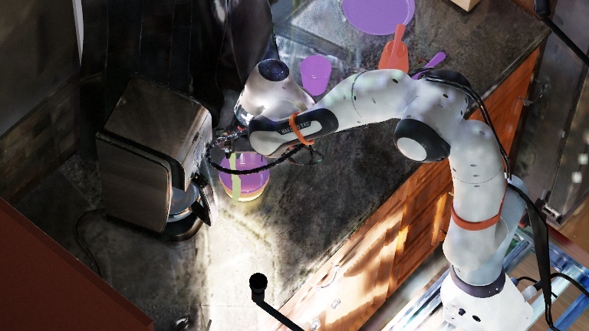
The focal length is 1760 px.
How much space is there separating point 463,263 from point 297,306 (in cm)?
59.2

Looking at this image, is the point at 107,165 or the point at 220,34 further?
the point at 220,34

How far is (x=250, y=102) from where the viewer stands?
12.920 ft

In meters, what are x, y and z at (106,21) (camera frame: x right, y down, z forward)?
(-0.408, -0.314, 3.813)

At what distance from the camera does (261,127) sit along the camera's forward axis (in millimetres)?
3836

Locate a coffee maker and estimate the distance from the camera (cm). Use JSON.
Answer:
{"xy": [134, 149], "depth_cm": 385.0}

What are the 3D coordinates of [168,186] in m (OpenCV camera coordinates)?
(-0.280, 0.047, 3.908)

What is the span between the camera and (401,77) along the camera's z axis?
3.651m

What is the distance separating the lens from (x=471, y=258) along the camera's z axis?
3.779 m

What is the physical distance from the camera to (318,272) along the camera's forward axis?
4.216m

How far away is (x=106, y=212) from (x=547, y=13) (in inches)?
43.98

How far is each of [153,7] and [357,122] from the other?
1.879 ft

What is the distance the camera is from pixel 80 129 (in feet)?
13.378

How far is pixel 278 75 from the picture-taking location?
12.706 feet

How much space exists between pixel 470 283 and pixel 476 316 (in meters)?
0.105

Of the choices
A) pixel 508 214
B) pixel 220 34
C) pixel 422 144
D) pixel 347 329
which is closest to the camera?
pixel 422 144

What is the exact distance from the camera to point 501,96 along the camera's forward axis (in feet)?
15.070

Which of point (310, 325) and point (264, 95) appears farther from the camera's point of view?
point (310, 325)

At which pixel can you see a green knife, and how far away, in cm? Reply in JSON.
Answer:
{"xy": [236, 178], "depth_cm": 413.4}

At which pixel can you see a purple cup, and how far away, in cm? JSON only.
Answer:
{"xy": [318, 73], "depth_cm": 437.0}
